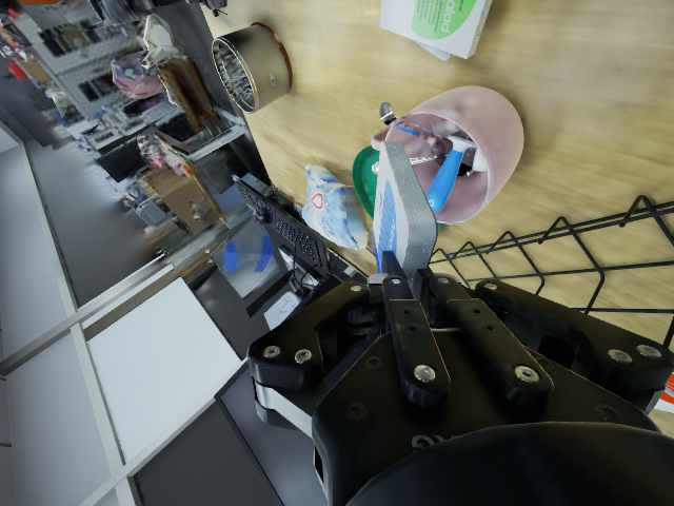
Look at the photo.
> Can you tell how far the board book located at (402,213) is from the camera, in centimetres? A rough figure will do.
14
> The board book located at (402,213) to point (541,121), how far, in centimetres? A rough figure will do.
23
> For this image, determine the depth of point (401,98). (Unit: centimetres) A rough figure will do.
37
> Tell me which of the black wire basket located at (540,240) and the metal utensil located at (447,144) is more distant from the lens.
metal utensil
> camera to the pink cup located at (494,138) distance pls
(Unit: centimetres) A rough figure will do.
24
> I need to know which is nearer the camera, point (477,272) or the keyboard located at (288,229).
point (477,272)
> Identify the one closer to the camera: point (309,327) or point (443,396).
point (443,396)
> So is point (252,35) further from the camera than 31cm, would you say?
Yes
